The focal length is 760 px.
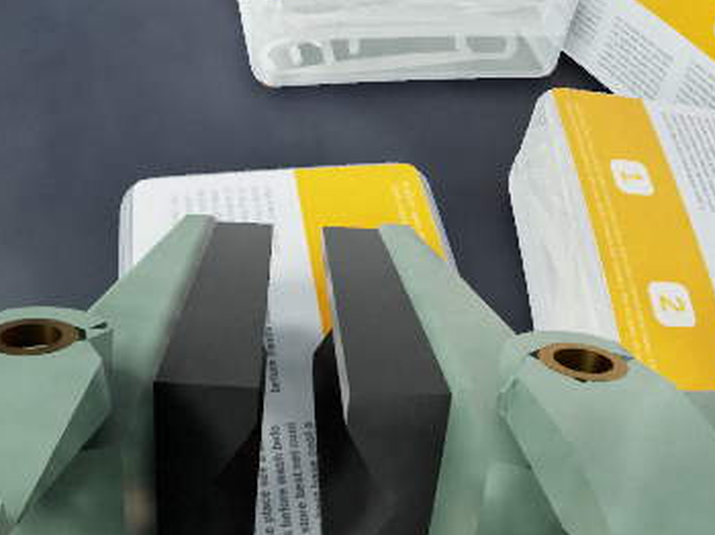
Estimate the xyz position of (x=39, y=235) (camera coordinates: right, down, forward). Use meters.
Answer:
(-0.069, -0.007, 0.155)

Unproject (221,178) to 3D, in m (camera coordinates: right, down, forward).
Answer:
(-0.023, -0.015, 0.129)

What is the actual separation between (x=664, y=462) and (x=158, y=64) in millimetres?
185

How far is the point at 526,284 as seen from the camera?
0.529 ft

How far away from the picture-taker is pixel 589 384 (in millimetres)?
43

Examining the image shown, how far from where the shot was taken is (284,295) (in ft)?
0.378

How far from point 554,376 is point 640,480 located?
0.034ft

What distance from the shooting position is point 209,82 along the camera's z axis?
0.192 meters

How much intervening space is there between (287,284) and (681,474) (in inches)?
3.38

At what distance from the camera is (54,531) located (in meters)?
0.041

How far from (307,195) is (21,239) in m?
0.069

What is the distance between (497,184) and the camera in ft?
0.588

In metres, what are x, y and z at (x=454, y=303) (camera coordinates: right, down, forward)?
(0.009, 0.003, 0.071)

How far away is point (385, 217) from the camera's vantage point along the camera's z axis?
5.01 inches

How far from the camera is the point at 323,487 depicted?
2.87 inches

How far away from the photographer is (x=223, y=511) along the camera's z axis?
60mm
